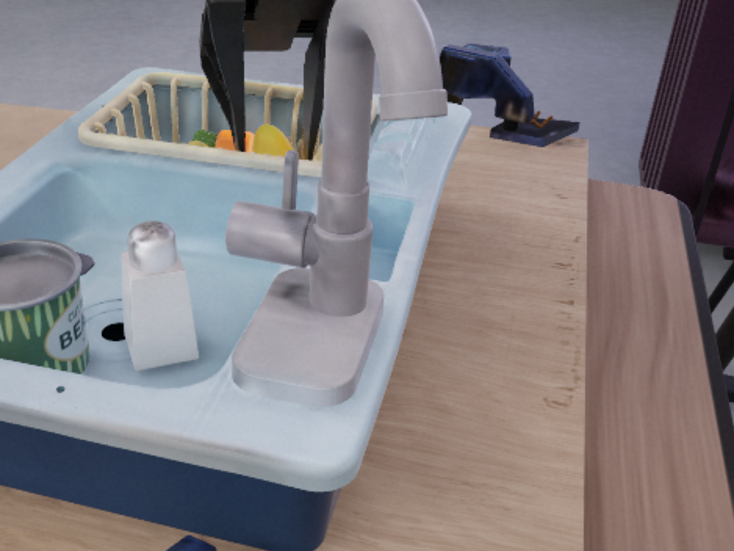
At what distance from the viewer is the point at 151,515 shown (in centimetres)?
39.4

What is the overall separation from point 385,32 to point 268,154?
274mm

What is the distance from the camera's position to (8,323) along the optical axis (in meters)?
0.399

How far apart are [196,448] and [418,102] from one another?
6.21 inches

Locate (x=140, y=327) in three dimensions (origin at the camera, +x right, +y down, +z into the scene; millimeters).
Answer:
(-116, 27, 436)

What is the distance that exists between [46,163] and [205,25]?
13.2 centimetres

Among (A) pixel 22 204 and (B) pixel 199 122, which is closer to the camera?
(A) pixel 22 204

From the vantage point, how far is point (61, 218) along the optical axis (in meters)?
0.544

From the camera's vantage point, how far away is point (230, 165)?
538 mm

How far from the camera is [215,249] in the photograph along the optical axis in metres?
0.551

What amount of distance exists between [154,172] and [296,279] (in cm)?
17.8

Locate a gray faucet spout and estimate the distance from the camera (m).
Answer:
[359,14], 0.294 m

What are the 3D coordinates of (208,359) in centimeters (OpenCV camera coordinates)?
(-8.6, 4.5, 46.2)

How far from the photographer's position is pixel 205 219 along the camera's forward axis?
1.799ft

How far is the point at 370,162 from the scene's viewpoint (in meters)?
0.531

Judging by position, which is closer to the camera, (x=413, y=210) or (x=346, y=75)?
(x=346, y=75)

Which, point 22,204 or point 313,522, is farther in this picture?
point 22,204

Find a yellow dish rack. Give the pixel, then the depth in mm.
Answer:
(233, 160), 536 mm

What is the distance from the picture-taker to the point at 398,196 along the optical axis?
518 mm

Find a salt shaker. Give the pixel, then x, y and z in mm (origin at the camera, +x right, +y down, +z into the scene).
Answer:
(149,310), at (-111, 18, 433)
